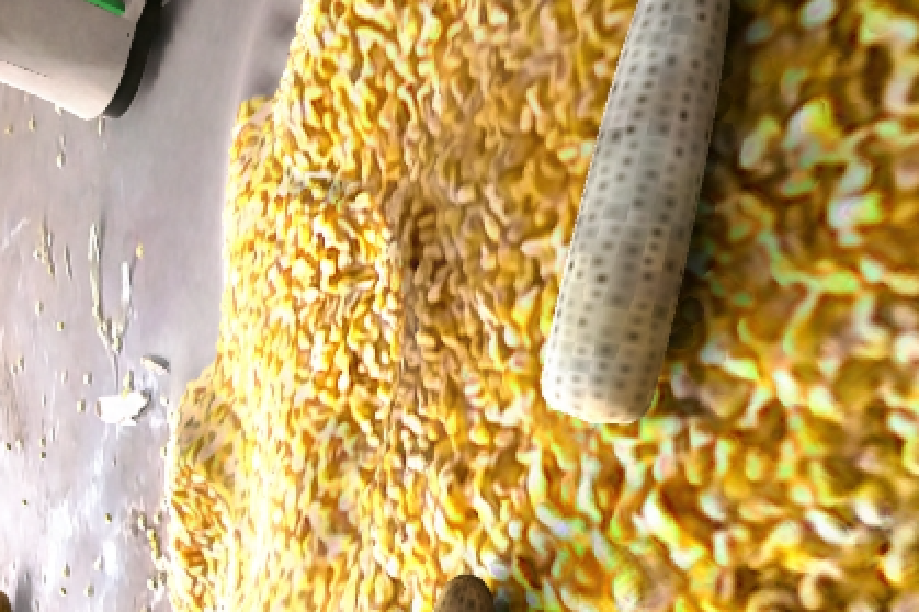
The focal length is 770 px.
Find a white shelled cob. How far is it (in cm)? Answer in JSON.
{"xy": [645, 110], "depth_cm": 20.8}
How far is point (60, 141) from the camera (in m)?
0.757
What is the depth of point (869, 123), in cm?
19.8
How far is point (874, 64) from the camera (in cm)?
20.0
